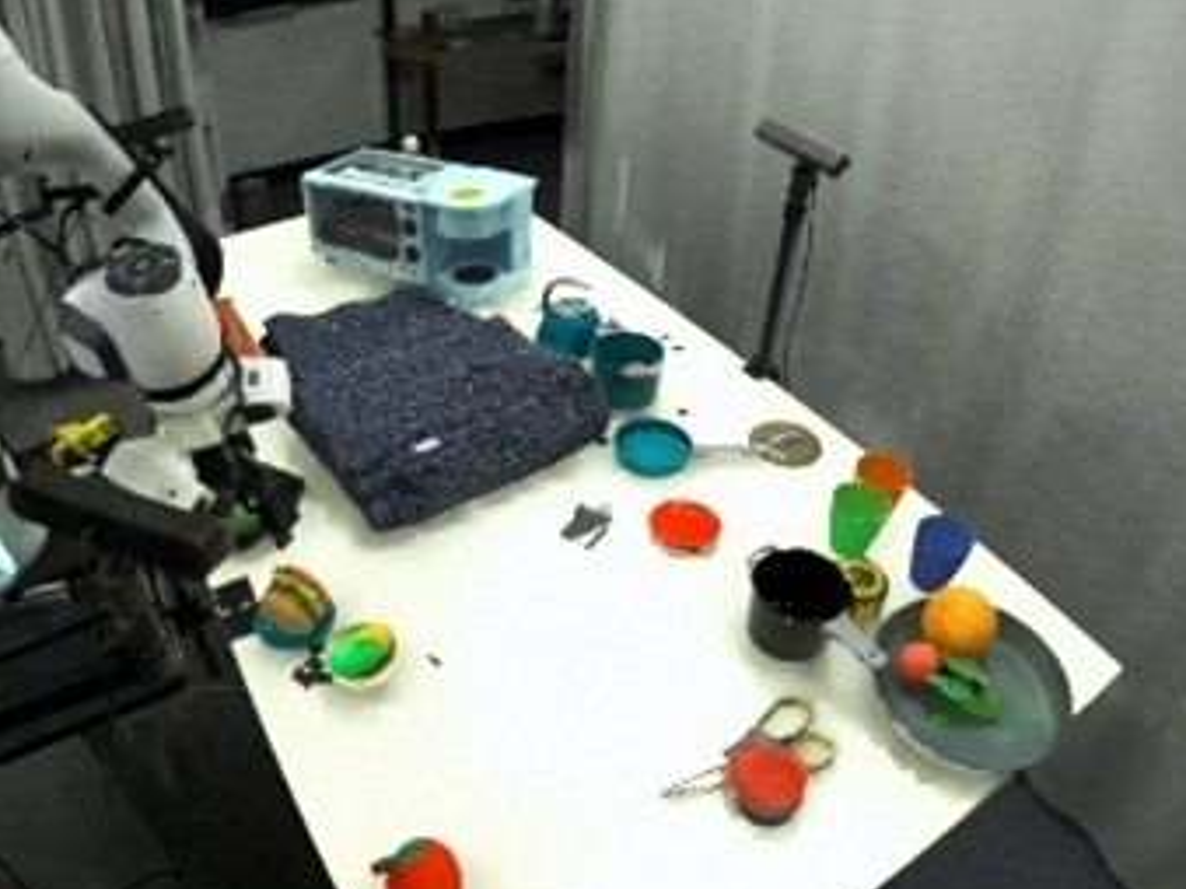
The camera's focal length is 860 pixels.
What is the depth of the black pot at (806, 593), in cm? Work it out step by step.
Physical span ≈ 12.7 cm
Edge pixels: (812, 661), (821, 553)
Span in pixels = sqrt((821 - 812)^2 + (661 - 553)^2) = 108 px
Depth = focal length * physical span / span in pixels = 860 * 12.7 / 108 = 101.1 cm
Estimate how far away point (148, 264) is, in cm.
59.7
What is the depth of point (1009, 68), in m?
1.177
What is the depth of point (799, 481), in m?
1.184
